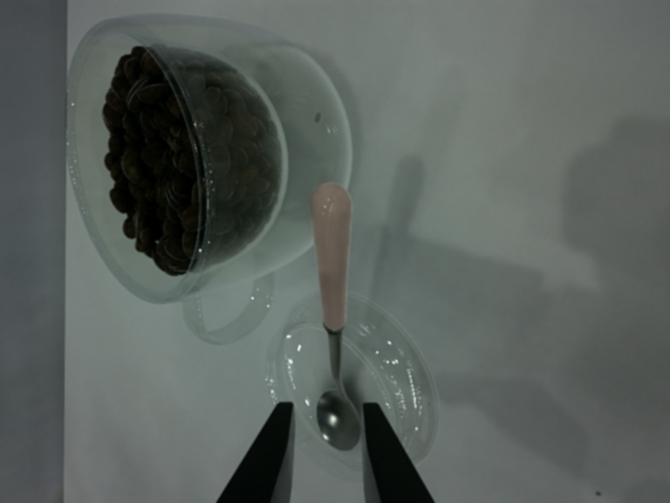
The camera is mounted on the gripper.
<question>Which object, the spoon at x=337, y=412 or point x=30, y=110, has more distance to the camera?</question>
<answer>That would be point x=30, y=110.</answer>
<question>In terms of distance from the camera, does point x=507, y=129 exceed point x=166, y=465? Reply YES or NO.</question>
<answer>NO</answer>
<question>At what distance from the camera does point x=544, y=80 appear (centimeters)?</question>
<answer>Estimated at 12.9 cm.</answer>
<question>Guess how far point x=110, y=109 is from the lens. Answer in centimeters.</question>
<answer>It's roughly 14.7 cm from the lens.</answer>
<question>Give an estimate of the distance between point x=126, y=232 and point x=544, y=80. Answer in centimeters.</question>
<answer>14.9 cm or so.</answer>
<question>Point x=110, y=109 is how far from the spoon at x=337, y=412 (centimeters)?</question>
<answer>I get 16.7 cm.</answer>
